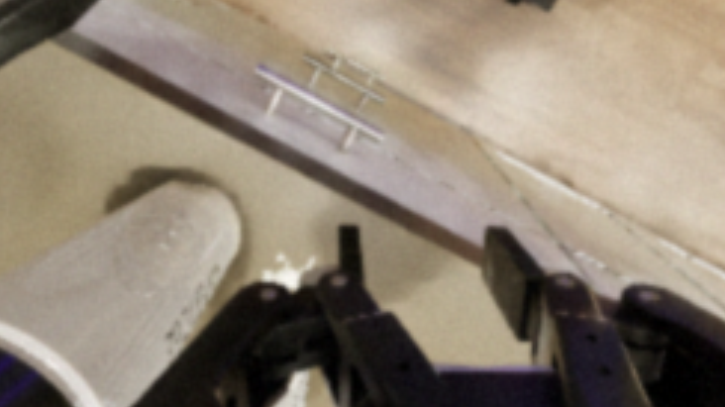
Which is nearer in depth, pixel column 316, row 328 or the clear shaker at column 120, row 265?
Pixel column 316, row 328.
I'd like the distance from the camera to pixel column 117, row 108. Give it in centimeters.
Approximately 27.5 centimeters.
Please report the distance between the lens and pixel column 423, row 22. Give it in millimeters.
Approximately 1102 millimeters.
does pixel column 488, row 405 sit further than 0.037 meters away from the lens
Yes.
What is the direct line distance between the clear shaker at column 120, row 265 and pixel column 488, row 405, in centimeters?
Approximately 15.9 centimeters.
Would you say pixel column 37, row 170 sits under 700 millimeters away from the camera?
Yes.
